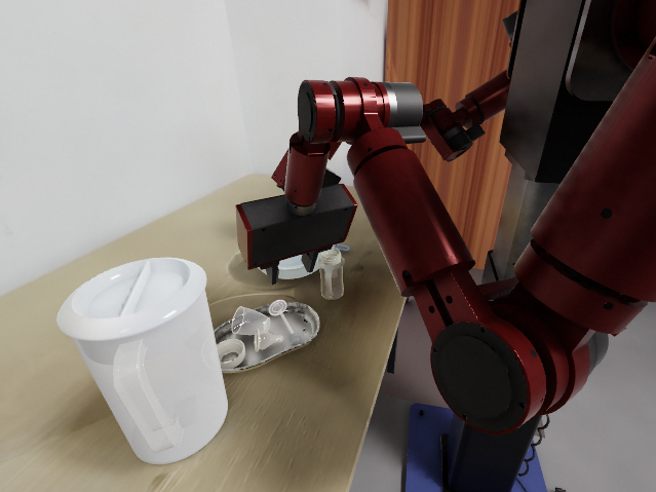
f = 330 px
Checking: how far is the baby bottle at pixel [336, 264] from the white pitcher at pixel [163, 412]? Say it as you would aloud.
three hundred sixty-seven millimetres
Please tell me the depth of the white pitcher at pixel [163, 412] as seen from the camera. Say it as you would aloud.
three hundred forty-two millimetres
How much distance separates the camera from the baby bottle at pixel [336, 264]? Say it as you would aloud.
six hundred thirty-six millimetres
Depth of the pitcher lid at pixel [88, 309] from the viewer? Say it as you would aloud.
three hundred fifty-three millimetres
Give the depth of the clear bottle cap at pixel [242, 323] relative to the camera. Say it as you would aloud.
five hundred seventy-six millimetres
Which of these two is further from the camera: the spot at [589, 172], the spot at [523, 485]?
the spot at [523, 485]
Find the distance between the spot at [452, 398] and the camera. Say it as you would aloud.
two hundred forty millimetres
